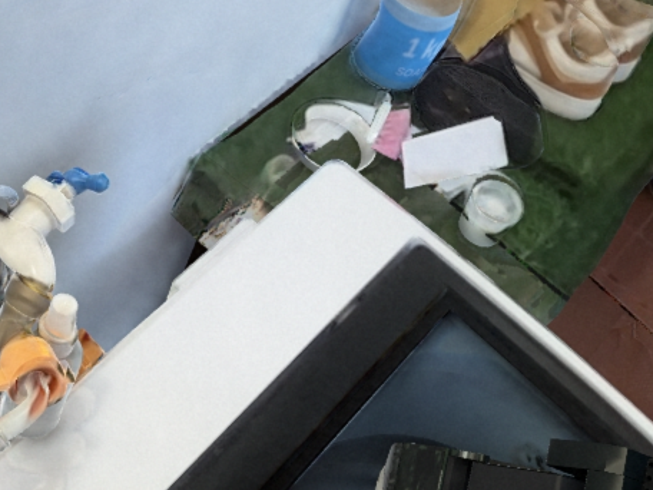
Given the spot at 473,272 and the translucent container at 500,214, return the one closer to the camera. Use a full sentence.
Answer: Of the two, the spot at 473,272 and the translucent container at 500,214, the one nearest the camera is the spot at 473,272.
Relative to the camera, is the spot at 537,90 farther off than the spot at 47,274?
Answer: Yes
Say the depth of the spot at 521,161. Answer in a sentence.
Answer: The distance between the camera and the spot at 521,161 comes out to 154.7 centimetres.
